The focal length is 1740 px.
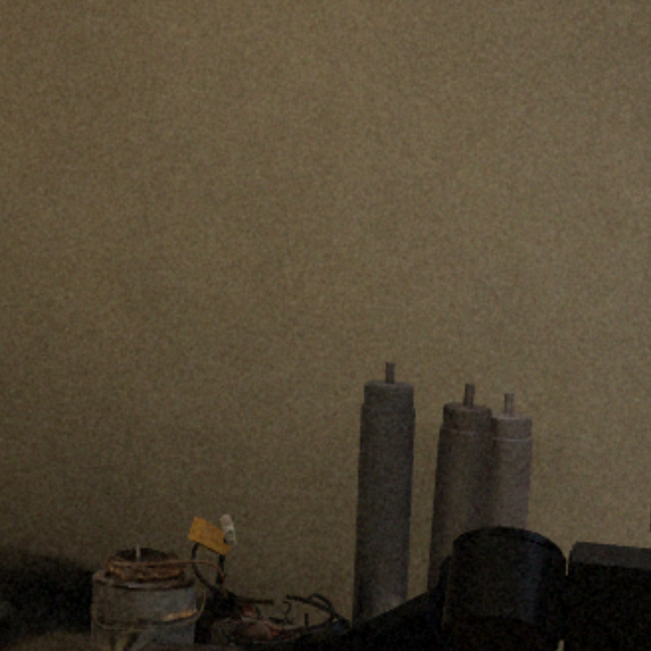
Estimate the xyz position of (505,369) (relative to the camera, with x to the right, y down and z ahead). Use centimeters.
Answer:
(34.0, 8.2, 328.6)

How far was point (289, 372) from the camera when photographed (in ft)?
10.997

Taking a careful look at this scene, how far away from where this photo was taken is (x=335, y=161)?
330.5 centimetres

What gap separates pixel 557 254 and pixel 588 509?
19.20 inches

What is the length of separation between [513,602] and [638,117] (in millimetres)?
1625

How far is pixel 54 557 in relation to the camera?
3.457m

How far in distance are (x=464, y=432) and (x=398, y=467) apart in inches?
4.97

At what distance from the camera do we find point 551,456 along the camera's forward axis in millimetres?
3285

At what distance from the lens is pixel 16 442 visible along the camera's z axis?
11.316 ft

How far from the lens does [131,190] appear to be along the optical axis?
3.372m

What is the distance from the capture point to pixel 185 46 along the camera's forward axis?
3.333 m

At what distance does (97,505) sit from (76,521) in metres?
0.055

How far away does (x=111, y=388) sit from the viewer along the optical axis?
11.187ft

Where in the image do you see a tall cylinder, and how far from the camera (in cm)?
[374,491], 289.8 cm

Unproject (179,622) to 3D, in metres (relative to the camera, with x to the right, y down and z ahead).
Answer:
(-0.234, 0.474, 2.784)
